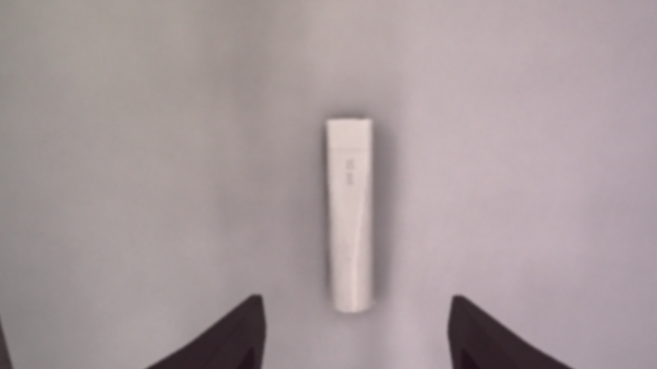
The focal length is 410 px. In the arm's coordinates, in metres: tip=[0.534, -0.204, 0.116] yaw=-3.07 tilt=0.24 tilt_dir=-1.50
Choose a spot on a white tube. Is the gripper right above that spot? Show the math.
White tube: pixel (351, 139)
Going straight down, the gripper lands at: (355, 240)
Error right in the image ≈ -0.002 m
Error up in the image ≈ 0.043 m
Image right, in the arm's axes = (cos(yaw), sin(yaw)) = (cos(-3.07), sin(-3.07)) = (-0.997, -0.072)
Image up, in the arm's axes = (-sin(yaw), cos(yaw)) = (0.072, -0.997)
Move = error right × image right + error up × image up = -0.002 × (-0.997, -0.072) + 0.043 × (0.072, -0.997) = (0.005, -0.043) m
New position = tip + move = (0.534, -0.204) + (0.005, -0.043) = (0.539, -0.247) m
Length of the move = √(0.005² + (-0.043)²) = 0.043 m
Lined up (within 0.02 m)? 0.043 ≥ 0.02, so no
